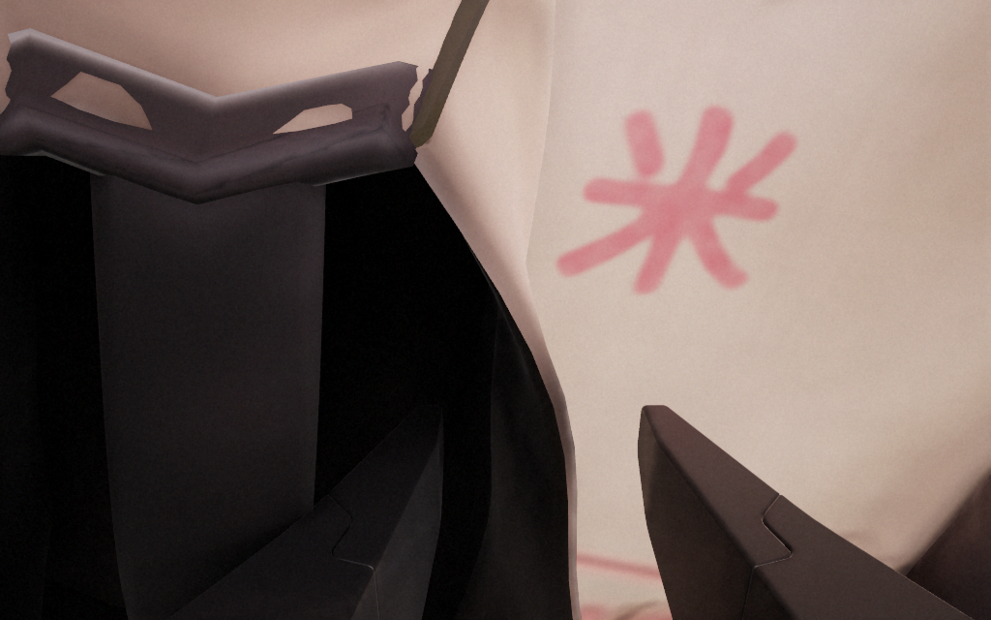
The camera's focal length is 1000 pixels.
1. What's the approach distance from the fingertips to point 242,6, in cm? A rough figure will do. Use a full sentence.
Projected onto the approach axis, the distance from the fingertips to point 242,6 comes to 2cm.
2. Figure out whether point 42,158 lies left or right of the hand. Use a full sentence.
The side of the gripper that point 42,158 is on is the left.
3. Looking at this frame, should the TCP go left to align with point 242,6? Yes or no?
Yes.
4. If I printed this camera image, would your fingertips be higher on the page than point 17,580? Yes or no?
Yes.
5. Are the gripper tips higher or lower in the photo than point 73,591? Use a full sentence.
The gripper tips are higher in the photo.
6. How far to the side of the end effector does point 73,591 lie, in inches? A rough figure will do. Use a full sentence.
The sideways correction needed to align the end effector with point 73,591 is 6in to the left.
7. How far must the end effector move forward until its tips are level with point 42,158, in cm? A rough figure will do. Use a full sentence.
The approach-axis offset between the TCP and point 42,158 is 8cm.
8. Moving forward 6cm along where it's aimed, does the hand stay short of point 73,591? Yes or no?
Yes.
